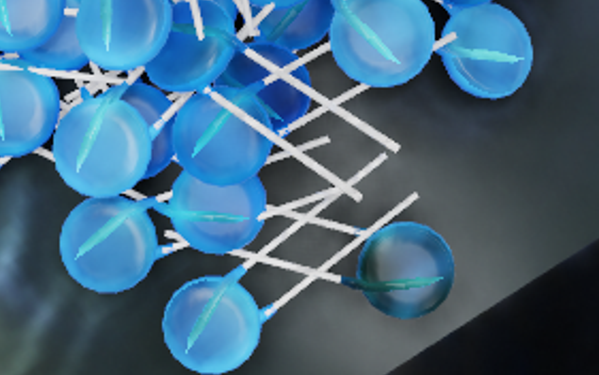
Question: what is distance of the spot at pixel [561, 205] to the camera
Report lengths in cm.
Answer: about 13.8 centimeters

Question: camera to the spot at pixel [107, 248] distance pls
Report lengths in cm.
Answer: about 13.1 centimeters

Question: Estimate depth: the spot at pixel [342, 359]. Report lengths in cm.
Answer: about 13.8 centimeters

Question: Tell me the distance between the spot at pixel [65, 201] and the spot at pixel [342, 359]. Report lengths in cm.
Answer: about 4.6 centimeters

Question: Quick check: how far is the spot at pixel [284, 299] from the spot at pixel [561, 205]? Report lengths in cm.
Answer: about 4.2 centimeters

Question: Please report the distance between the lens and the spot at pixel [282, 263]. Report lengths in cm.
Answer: about 13.4 centimeters

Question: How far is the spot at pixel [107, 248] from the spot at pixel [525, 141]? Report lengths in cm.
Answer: about 6.1 centimeters

